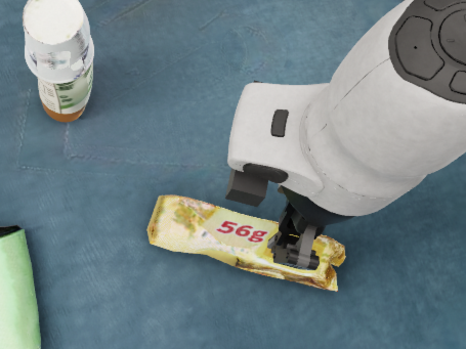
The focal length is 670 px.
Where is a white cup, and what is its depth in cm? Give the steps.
Position in the image: (59, 36)
Opposite edges: (24, 36), (90, 32)
Span in pixels = sqrt((90 - 24)^2 + (36 - 32)^2) = 66 px
Physical span: about 6.1 cm
Distance = focal length * physical span / span in pixels = 670 * 6.1 / 66 = 61.9 cm
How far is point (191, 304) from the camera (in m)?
0.727
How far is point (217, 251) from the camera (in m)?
0.714
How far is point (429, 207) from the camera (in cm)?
78.7
